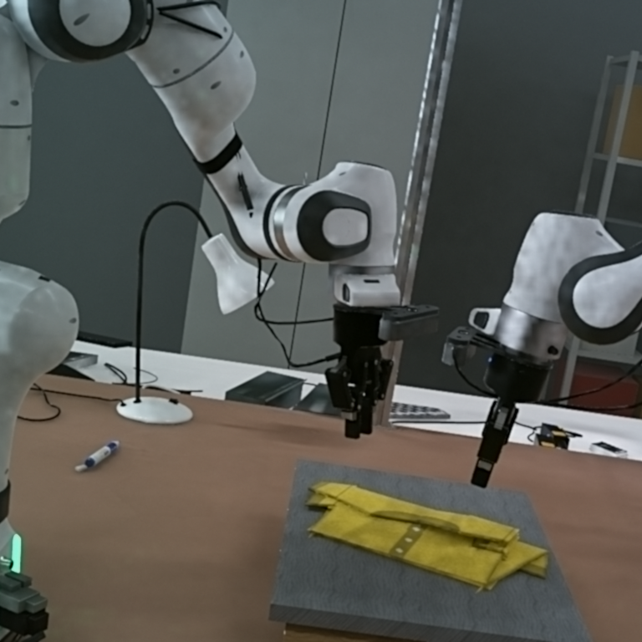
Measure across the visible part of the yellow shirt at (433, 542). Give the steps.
Real size ≈ 33.4 cm
Endpoints: (304, 504), (545, 575)
Size in pixels = √((545 - 304)² + (575 - 504)²) = 251 px
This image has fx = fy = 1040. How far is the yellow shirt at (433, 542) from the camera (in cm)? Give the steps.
Depth = focal length · real size / size in pixels = 1040 · 33.4 / 251 = 138.4 cm
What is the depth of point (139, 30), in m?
1.033
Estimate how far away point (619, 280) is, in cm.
113.7
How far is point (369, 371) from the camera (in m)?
1.402
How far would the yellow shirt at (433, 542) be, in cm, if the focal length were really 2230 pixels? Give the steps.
Depth = focal length · real size / size in pixels = 2230 · 33.4 / 251 = 296.7 cm
